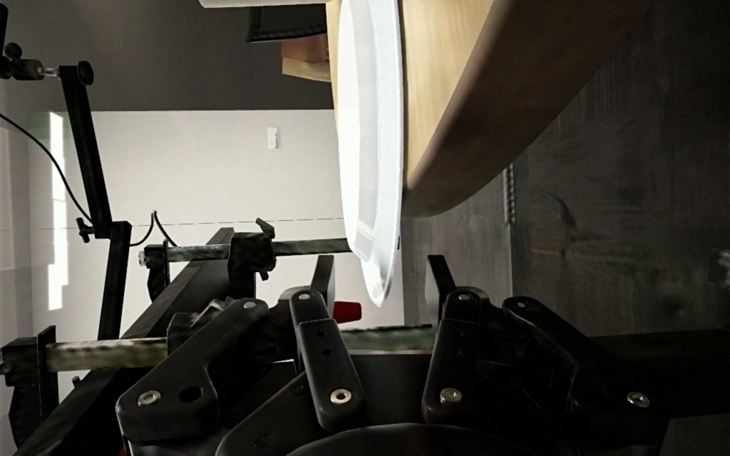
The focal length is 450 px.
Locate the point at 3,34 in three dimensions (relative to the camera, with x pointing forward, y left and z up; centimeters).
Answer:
(59.7, 47.8, 25.6)

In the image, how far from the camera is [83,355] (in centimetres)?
23.6

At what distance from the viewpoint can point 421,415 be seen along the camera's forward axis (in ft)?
0.358

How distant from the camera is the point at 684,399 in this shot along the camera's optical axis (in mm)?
387

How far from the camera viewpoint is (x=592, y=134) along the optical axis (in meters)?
1.216

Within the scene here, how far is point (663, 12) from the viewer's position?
96.0cm

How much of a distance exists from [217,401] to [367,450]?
0.060 metres

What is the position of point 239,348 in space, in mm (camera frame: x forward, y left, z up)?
(161, 45, -43)

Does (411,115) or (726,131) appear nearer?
(411,115)

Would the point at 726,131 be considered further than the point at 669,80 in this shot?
No

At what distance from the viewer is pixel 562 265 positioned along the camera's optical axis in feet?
4.555

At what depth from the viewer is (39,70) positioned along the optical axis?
0.601 meters

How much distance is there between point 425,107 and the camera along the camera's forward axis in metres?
0.129

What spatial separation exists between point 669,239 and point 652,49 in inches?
16.49

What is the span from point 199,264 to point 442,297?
0.331 m

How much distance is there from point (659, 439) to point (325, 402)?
0.281 feet

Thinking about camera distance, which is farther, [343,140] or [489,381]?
[343,140]
